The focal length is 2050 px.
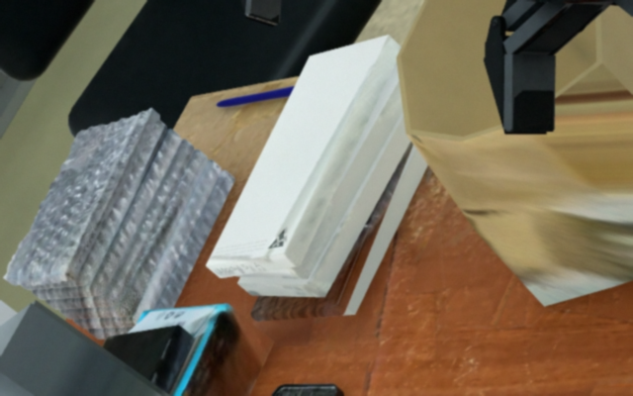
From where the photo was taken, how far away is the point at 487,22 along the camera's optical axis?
1.243 metres

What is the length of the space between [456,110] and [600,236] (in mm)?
122

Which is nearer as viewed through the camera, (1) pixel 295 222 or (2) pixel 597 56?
(2) pixel 597 56

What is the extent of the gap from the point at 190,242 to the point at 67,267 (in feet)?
0.355

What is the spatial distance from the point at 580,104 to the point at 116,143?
0.554m

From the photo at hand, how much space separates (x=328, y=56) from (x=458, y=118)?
0.814 ft

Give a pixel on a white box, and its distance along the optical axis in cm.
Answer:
[318, 106], 140.2 cm

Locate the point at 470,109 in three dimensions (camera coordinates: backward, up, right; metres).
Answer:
(-1.217, 0.053, 0.091)

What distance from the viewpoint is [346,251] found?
4.417 ft

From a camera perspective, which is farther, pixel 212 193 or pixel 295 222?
pixel 212 193

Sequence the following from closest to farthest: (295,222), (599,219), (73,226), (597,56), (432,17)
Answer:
(597,56) → (599,219) → (432,17) → (295,222) → (73,226)

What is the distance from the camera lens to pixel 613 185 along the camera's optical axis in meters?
1.111

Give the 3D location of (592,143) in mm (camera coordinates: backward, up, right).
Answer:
(-1087, 29, 147)

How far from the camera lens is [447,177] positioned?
116.1 centimetres

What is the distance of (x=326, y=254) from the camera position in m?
1.337

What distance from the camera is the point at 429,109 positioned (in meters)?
1.190

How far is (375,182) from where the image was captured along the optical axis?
1.362 m

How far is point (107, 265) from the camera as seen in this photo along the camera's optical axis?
1.492m
